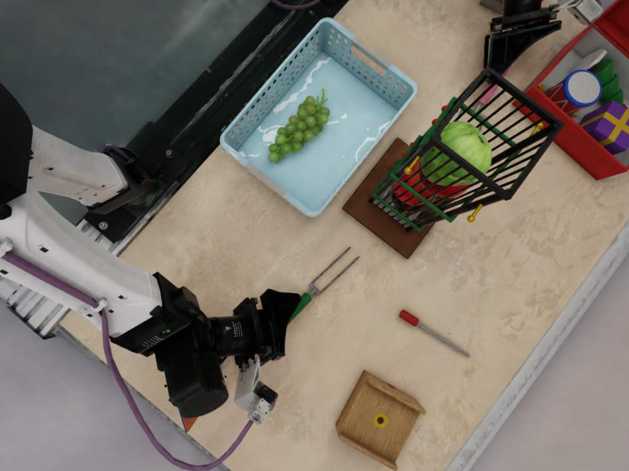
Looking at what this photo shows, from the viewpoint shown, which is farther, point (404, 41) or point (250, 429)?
point (404, 41)

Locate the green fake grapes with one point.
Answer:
(301,133)

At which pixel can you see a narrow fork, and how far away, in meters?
(307,298), 0.610 meters

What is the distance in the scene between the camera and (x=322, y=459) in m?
0.61

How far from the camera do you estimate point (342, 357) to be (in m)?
0.63

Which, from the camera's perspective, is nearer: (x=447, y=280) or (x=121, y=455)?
(x=121, y=455)

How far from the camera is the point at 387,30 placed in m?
0.69

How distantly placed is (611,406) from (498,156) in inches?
16.17

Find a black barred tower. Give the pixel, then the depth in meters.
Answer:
[400,238], 0.643 meters

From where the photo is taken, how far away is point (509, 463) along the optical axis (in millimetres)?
579

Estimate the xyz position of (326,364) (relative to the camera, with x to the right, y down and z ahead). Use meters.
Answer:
(0.022, 0.235, 0.627)

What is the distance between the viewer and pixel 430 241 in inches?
25.83

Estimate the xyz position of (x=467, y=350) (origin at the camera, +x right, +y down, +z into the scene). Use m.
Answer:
(0.284, 0.214, 0.640)

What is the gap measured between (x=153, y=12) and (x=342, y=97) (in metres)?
0.40

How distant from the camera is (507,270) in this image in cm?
65.7

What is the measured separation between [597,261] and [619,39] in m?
0.41

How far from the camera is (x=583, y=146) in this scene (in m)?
0.64

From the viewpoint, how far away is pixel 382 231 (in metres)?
0.64

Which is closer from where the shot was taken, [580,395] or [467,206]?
[467,206]

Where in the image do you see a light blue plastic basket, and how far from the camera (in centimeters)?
(305, 187), 65.3 centimeters

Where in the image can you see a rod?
[413, 322]

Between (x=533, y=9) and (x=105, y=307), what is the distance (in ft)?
2.45

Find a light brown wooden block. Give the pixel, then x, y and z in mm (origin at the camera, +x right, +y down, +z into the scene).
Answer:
[371, 420], at (97, 313, 583)
